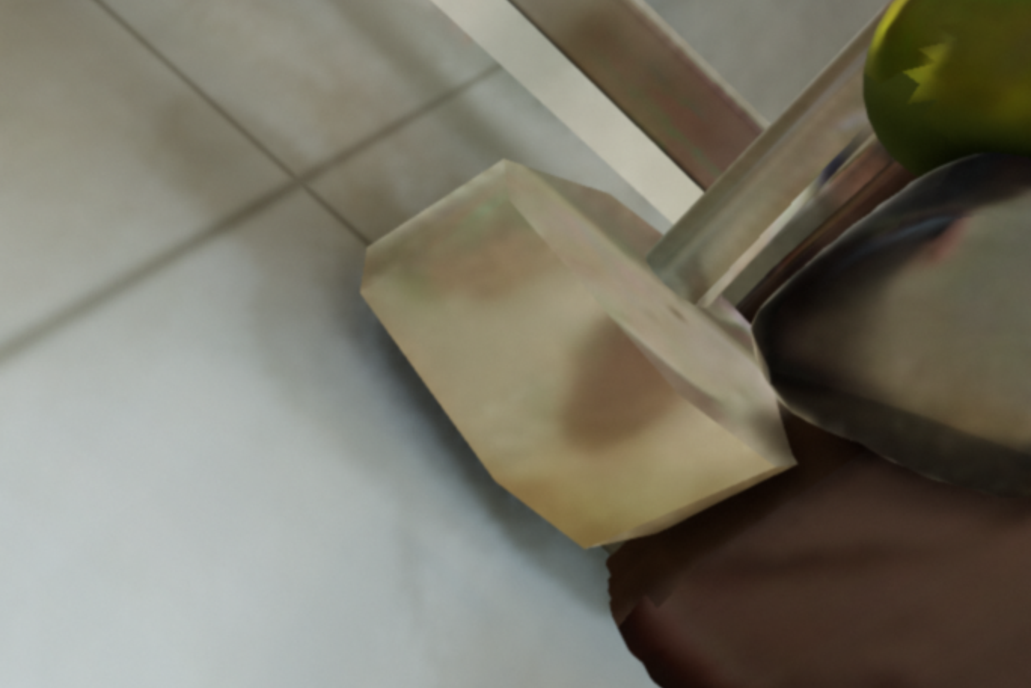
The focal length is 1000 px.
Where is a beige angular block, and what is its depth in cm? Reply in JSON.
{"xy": [517, 314], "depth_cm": 31.2}
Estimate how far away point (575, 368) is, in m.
0.30
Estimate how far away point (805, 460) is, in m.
0.29
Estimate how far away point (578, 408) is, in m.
0.30
